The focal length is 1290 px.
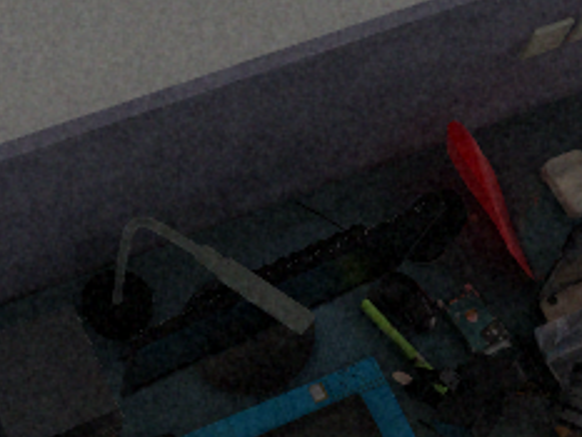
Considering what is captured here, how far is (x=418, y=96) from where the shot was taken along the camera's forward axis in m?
2.149

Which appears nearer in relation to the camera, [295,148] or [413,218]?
[413,218]

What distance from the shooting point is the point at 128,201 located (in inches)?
78.21

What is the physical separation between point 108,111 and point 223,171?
37.5 cm

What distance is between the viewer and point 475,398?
2030mm

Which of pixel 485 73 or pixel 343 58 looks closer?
pixel 343 58

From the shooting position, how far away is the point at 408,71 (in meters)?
2.035

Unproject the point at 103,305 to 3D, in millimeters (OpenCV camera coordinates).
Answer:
(-311, 145, 2133)

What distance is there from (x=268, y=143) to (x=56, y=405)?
52.2cm

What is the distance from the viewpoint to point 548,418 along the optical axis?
1.947m

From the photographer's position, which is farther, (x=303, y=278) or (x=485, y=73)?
(x=485, y=73)

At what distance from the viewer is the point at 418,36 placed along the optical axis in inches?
76.10

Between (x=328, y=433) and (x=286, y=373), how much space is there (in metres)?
0.121

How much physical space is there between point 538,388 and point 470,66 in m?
0.557

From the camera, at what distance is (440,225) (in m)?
2.125

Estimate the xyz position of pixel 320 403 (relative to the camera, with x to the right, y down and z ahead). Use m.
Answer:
(0.049, 0.306, 2.146)

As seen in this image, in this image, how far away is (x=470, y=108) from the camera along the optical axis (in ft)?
7.608
